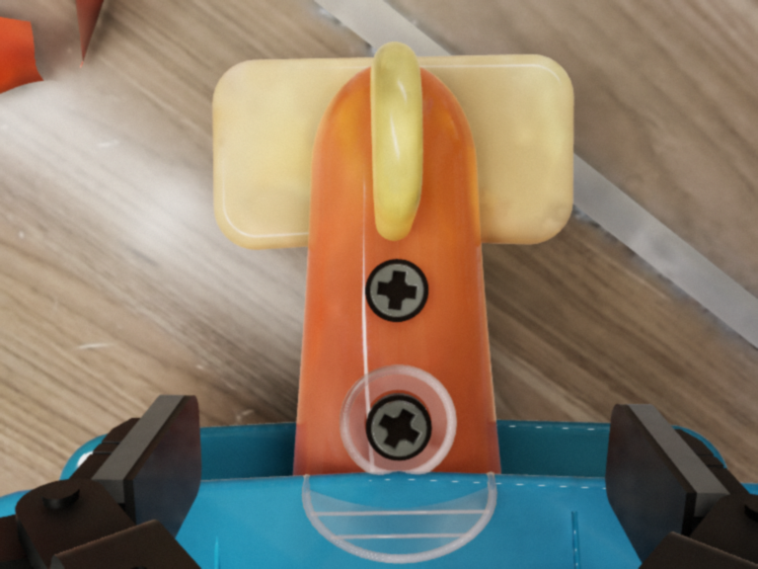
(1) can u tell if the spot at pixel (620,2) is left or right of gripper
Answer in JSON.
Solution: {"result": "right"}
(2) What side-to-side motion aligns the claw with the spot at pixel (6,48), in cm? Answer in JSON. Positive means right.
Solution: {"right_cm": -14.4}
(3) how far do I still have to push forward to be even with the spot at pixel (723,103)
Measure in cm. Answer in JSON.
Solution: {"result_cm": 16.4}
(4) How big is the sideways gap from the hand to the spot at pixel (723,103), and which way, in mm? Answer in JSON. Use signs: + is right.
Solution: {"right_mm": 134}
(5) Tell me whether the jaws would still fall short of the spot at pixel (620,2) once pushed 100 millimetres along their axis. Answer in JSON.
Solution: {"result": true}
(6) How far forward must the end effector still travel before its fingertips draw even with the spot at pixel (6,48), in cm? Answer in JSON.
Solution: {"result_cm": 12.9}
